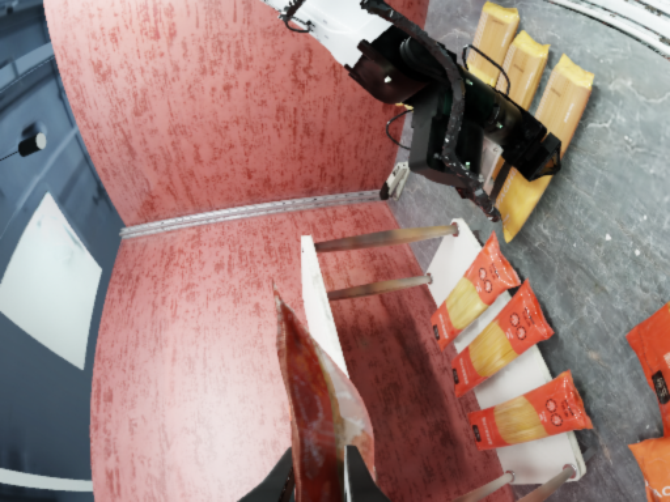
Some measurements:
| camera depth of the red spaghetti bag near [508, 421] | 0.356 m |
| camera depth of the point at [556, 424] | 0.260 m |
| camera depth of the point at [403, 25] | 0.179 m |
